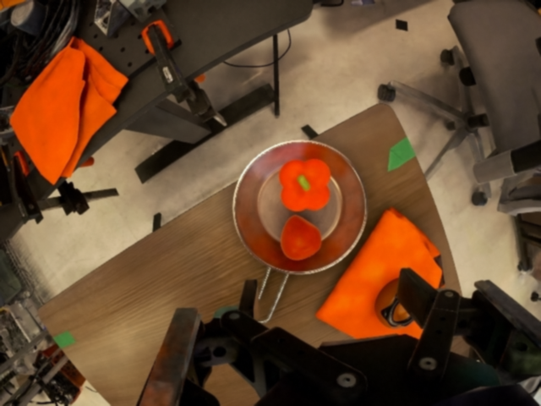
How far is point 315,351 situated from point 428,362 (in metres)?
0.036

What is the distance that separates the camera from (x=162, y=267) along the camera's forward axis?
0.988ft

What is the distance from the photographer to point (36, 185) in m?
0.285

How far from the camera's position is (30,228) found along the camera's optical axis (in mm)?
1036

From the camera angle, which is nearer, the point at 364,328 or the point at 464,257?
the point at 364,328

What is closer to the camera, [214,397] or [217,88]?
[214,397]

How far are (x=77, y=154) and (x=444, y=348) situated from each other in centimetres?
37.8

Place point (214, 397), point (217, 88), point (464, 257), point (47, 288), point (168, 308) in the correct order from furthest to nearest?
point (47, 288) → point (464, 257) → point (217, 88) → point (168, 308) → point (214, 397)

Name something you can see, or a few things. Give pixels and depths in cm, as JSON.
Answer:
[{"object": "orange folded cloth", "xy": [71, 90], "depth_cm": 24.1}, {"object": "orange bell pepper", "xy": [303, 194], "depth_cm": 22.8}, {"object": "red fruit", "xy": [297, 244], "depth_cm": 25.3}, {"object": "clamp", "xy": [172, 82], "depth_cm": 22.1}, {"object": "office chair", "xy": [505, 70], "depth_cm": 41.7}]

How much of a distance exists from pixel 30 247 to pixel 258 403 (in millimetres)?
1647

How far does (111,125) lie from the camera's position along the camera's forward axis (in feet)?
0.895

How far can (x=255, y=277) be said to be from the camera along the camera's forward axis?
30.1 cm

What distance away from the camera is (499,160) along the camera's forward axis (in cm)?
42.9

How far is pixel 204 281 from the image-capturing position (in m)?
0.303

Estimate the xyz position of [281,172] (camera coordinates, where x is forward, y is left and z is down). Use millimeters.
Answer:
(230, -9, -26)

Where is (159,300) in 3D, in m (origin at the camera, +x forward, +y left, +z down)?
(0.308, 0.141, 0.124)

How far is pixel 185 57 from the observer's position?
261 mm

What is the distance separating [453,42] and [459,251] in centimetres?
94.6
